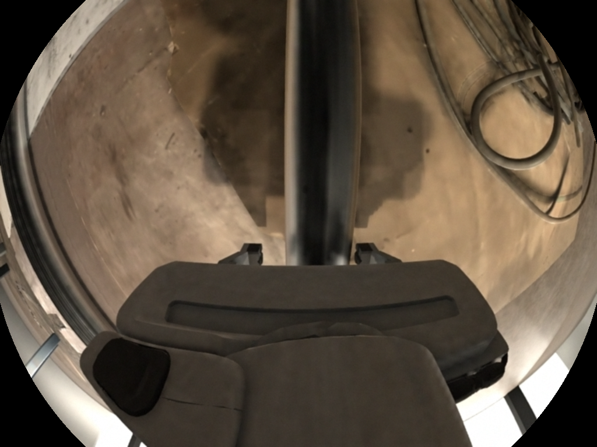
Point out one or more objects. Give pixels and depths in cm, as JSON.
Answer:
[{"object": "dark grey metal pipe", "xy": [309, 73], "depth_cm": 10.4}, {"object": "coiled cable", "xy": [485, 92], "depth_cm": 11.6}]

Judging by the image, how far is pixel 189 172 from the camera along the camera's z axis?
0.186 metres

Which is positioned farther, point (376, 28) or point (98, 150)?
point (98, 150)

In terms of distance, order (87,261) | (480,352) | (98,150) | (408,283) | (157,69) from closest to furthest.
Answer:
(480,352) < (408,283) < (157,69) < (98,150) < (87,261)

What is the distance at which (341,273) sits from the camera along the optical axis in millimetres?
113

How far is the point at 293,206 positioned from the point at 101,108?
0.900 feet

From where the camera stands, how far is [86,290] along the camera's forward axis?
265 millimetres

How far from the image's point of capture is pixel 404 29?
4.81 inches

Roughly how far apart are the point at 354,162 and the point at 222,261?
0.110 m

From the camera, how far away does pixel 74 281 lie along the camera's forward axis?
0.240m

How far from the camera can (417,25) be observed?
0.118 meters

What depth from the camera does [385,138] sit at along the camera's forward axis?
6.43 inches

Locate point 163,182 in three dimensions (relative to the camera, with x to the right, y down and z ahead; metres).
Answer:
(-0.142, -0.043, 0.190)

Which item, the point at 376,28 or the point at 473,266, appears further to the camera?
the point at 473,266

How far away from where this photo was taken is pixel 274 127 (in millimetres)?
162

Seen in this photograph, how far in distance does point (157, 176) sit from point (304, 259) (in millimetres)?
176

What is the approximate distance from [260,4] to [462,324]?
0.894 feet

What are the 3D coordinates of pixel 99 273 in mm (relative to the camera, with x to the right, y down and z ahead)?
(-340, 85, 243)
